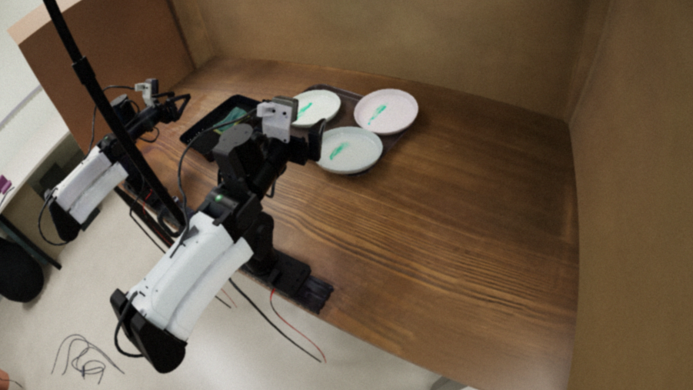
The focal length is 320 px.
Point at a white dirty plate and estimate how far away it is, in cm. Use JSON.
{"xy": [385, 114], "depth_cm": 91.0}
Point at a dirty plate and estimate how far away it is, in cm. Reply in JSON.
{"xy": [357, 147], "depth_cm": 84.4}
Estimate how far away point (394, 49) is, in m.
0.985
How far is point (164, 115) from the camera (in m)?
0.773
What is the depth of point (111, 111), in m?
0.472
